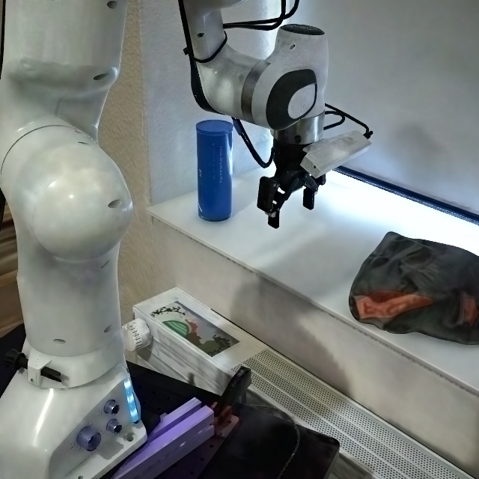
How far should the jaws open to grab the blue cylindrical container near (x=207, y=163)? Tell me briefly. That'd be about 0.07 m.
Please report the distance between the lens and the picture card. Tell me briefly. I'd estimate 1.37 m.
